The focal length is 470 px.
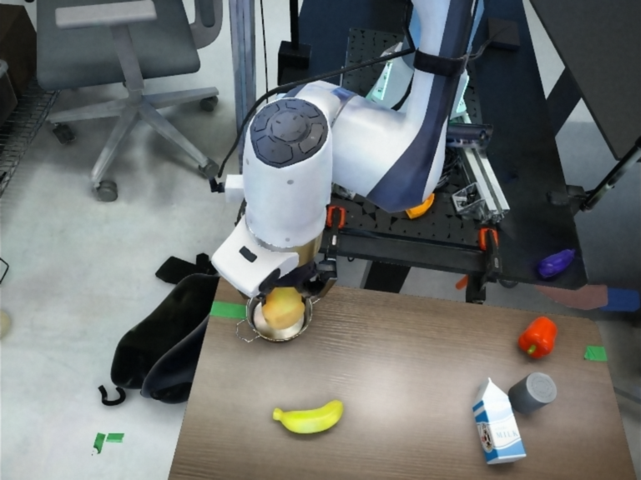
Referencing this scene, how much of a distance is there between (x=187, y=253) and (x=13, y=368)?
58.8 cm

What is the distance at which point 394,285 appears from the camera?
1.018m

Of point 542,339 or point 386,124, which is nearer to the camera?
point 386,124

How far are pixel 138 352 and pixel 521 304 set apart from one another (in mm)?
1216

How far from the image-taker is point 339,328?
738 millimetres

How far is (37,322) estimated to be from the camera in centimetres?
142.2

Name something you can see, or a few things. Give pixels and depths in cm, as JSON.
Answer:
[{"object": "yellow banana", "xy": [321, 419], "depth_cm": 62.8}, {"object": "blue white milk carton", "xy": [497, 436], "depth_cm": 62.7}, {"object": "chair", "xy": [153, 42], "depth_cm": 144.7}, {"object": "purple eggplant", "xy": [551, 262], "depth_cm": 77.8}]

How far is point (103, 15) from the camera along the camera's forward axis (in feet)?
3.872

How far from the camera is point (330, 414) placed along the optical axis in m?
0.634

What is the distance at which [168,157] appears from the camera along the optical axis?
1.828m

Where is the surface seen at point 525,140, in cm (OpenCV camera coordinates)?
(43.0, -20.9, 99.1)

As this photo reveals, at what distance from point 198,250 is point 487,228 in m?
1.062

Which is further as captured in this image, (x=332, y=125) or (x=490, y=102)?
(x=490, y=102)

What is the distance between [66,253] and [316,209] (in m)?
1.386

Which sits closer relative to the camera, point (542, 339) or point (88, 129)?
point (542, 339)

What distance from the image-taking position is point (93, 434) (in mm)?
1266

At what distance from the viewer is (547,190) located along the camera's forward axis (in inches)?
36.02

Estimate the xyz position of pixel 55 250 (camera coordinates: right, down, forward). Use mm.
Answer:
(-877, 35, 1563)
